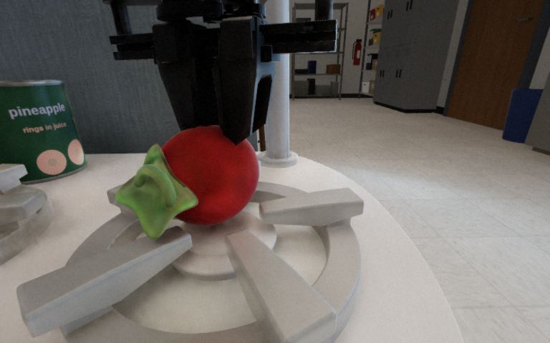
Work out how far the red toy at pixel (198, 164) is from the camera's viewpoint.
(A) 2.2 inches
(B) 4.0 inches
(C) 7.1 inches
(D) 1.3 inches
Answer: B
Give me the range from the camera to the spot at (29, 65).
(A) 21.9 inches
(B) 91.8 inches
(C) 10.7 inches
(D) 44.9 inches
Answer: C
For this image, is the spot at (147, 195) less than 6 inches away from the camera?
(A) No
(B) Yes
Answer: B
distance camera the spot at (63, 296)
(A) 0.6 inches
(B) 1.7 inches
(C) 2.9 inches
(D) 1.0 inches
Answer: C
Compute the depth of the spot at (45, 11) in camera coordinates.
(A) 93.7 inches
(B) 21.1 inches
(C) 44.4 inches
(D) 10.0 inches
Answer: D
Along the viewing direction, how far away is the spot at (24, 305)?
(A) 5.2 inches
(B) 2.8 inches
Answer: B
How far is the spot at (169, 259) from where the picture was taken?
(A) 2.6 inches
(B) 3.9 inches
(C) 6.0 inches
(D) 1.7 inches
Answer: B
